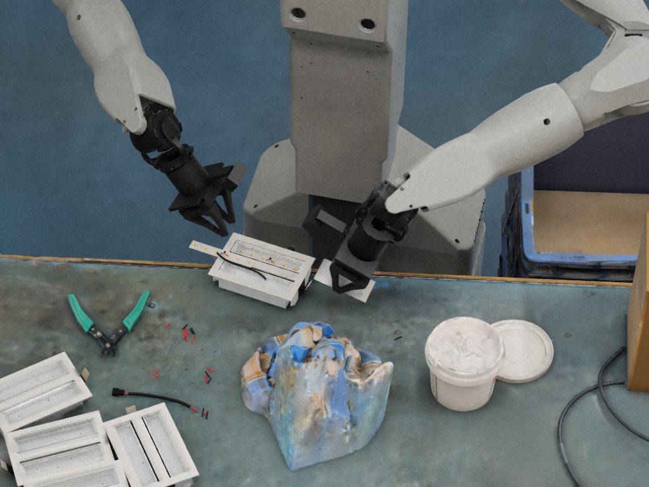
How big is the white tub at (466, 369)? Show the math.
Physical span ≈ 14.9 cm
Edges: (458, 317), (475, 408)
Apparent span = √((475 - 458)² + (408 - 317)²) = 93 px
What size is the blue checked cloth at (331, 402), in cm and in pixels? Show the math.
Physical span ≈ 22.5 cm
Edges: (284, 334), (362, 447)
Apparent span = √((362 - 284)² + (447 - 334)²) = 137 px
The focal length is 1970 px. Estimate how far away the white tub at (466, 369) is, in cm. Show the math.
Distance = focal length × physical span / apparent span = 1970 × 14.9 / 93 = 315.6 cm
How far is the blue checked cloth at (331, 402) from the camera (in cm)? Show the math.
Distance = focal length × physical span / apparent span = 1970 × 22.5 / 137 = 323.5 cm
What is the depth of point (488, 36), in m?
4.968
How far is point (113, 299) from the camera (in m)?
3.313
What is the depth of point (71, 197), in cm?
457.8
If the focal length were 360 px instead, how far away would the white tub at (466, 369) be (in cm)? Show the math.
Distance = focal length × physical span / apparent span = 360 × 14.9 / 93 = 57.7 cm
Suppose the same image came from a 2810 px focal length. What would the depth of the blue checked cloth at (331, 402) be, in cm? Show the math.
Distance = focal length × physical span / apparent span = 2810 × 22.5 / 137 = 461.5 cm
